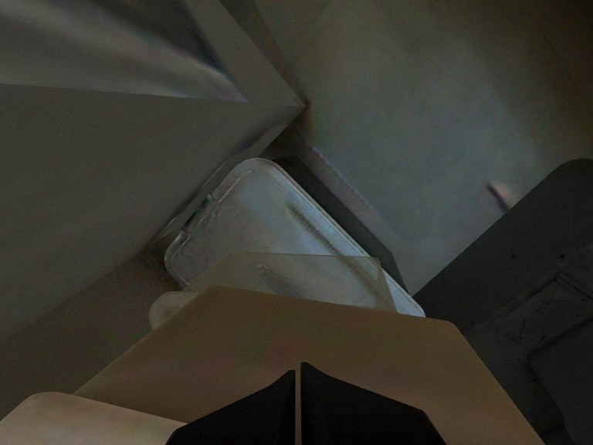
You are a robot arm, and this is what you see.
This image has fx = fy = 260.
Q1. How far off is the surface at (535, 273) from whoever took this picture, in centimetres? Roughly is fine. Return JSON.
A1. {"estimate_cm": 42}

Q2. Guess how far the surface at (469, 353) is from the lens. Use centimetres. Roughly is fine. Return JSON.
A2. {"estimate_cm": 17}

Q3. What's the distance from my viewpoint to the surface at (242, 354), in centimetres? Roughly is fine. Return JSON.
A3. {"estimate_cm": 16}

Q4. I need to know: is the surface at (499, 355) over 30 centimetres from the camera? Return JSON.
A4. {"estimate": true}

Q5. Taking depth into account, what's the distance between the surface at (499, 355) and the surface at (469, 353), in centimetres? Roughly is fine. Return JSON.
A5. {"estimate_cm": 41}

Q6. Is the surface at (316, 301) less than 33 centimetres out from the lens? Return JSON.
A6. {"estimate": true}

